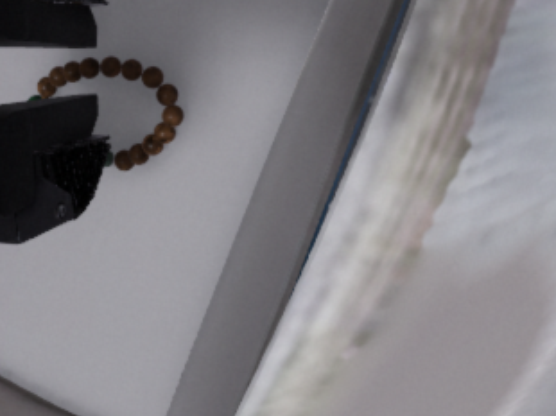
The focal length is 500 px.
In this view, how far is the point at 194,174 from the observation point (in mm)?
214

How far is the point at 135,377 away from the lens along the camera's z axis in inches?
9.93

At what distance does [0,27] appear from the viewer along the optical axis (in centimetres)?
10.5

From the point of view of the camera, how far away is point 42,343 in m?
0.25

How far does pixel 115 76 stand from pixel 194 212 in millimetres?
69

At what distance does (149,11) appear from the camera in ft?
0.63

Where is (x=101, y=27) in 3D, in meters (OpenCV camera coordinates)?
(-0.078, -0.077, 0.197)

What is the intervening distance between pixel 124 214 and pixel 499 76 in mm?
175

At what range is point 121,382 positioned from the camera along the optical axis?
0.835 ft

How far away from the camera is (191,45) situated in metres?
0.20

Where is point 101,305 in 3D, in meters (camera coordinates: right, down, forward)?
(-0.090, 0.051, 0.239)

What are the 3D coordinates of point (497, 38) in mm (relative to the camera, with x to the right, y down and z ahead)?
(46, -35, 92)

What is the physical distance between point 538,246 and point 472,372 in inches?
2.34

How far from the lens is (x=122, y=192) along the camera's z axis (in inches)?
8.63

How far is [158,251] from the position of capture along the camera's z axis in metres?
0.23

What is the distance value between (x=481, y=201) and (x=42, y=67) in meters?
0.19

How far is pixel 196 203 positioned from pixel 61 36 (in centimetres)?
9.7

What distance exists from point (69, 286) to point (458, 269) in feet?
0.63
